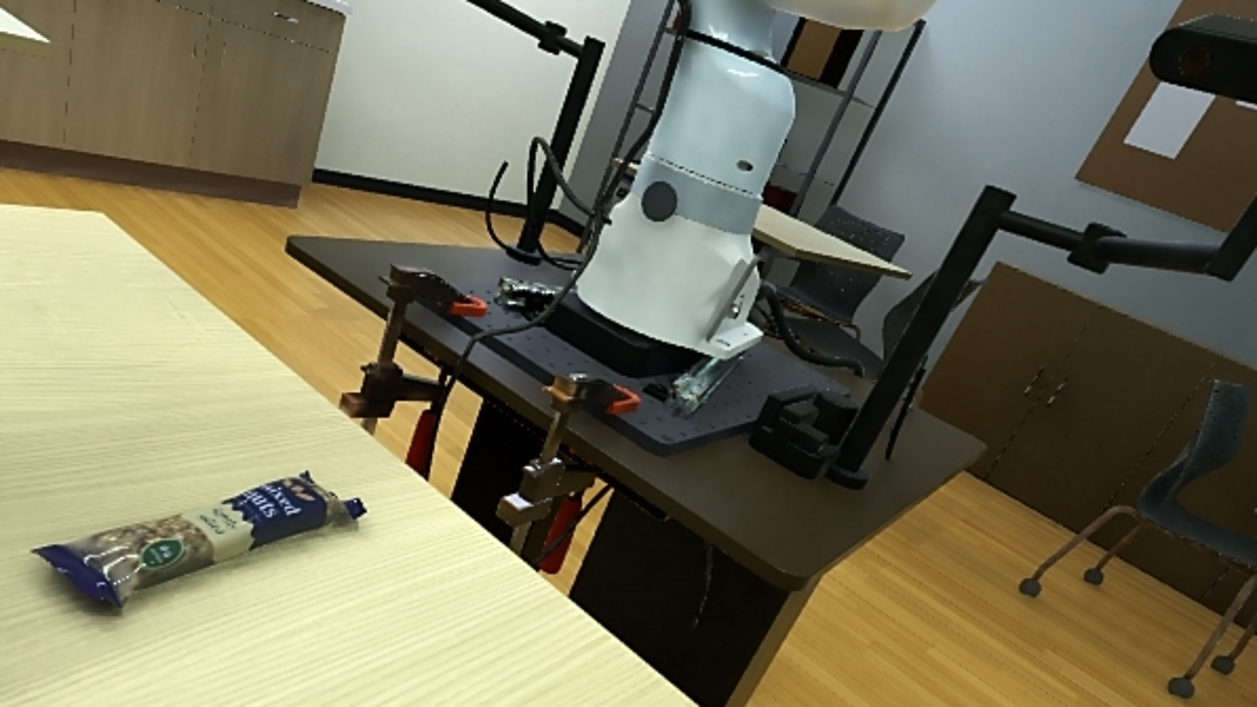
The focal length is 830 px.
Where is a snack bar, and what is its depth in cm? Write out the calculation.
Pixel: (241, 518)
Edge pixels: (69, 580), (358, 498)
Apparent size = sqrt((358 - 69)^2 + (580 - 498)^2) = 300 px
True size: about 15.6 cm
Distance from the camera = focal length * true size / apparent size = 830 * 15.6 / 300 = 43.2 cm
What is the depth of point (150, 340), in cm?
58.0
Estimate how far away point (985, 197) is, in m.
0.642
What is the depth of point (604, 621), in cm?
128.0
